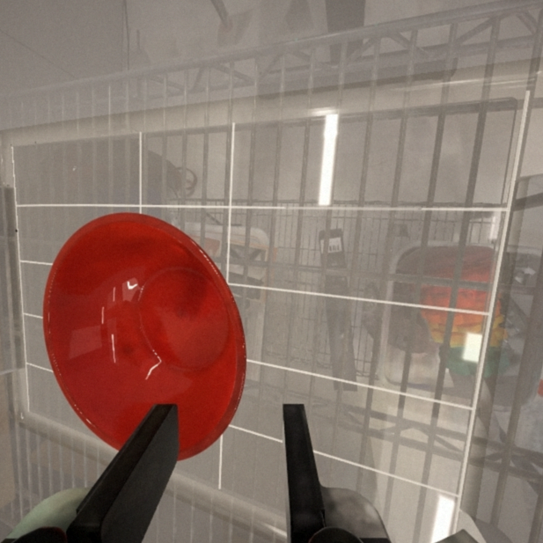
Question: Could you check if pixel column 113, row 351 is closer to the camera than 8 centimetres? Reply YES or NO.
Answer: NO.

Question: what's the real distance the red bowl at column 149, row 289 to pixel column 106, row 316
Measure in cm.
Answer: 3.9 centimetres.

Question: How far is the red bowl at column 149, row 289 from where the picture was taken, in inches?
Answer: 8.1 inches.

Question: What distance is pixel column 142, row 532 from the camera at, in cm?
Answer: 6.2 centimetres.

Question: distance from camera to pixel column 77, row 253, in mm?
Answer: 164 millimetres.

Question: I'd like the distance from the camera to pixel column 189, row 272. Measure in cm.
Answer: 19.2 centimetres.

